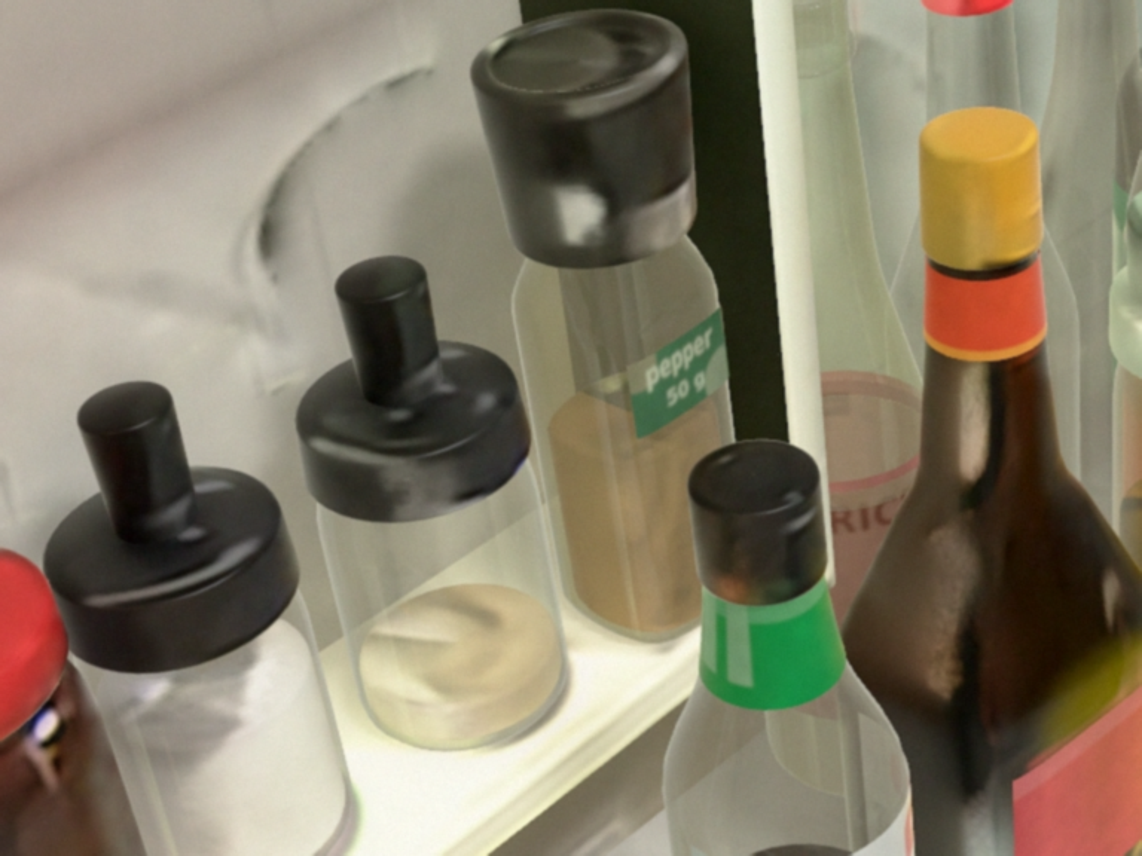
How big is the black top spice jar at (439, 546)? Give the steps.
Real span ≈ 14.4 cm
Endpoints: (367, 258), (489, 744)
Apparent span = √((489 − 367)² + (744 − 258)²) = 501 px
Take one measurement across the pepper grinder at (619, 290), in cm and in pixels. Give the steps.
Real span ≈ 18.3 cm
Endpoints: (570, 11), (681, 635)
Apparent span = √((681 − 570)² + (635 − 11)²) = 634 px
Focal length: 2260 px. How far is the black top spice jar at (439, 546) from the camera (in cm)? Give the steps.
Depth = focal length × real span ÷ apparent span = 2260 × 14.4 ÷ 501 = 65.0 cm
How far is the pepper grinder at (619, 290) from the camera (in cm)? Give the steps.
Depth = focal length × real span ÷ apparent span = 2260 × 18.3 ÷ 634 = 65.2 cm
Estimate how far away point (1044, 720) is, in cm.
67.6
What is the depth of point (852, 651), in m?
0.697
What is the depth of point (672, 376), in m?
0.622
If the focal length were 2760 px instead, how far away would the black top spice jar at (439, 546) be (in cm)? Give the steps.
Depth = focal length × real span ÷ apparent span = 2760 × 14.4 ÷ 501 = 79.3 cm
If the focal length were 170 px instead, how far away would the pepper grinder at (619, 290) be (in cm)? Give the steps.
Depth = focal length × real span ÷ apparent span = 170 × 18.3 ÷ 634 = 4.9 cm
